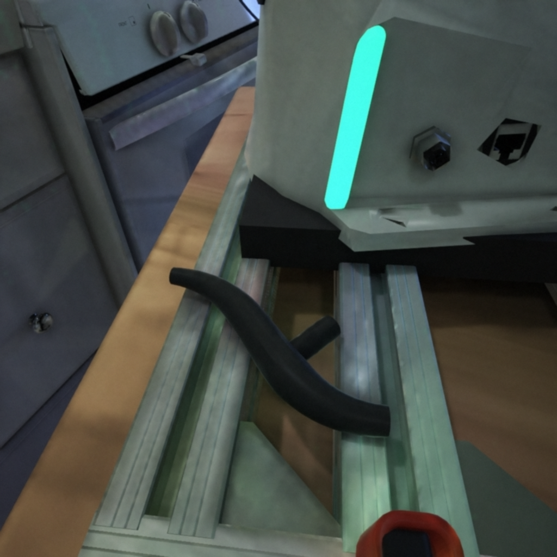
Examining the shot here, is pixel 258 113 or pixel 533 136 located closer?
pixel 533 136

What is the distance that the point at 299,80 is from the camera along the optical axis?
7.51 inches

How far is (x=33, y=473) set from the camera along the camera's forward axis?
0.567 ft

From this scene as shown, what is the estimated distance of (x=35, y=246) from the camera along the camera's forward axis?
1.880 feet

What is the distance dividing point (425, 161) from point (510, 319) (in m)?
0.10

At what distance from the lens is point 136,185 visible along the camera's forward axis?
634mm

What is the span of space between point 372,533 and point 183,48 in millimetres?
693

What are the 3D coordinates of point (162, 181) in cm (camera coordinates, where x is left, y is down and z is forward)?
(18.7, -15.6, 68.6)

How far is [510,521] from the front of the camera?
12.4 cm

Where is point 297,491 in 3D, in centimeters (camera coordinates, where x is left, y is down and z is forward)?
(-0.6, 6.6, 13.1)

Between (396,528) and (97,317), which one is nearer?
(396,528)

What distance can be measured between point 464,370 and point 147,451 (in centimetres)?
15.1

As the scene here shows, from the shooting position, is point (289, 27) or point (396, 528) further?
point (289, 27)

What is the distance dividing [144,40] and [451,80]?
0.54 meters

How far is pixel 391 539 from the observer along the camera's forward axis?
4.09 inches

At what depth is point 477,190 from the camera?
20.6 cm

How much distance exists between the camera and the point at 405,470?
0.14 meters
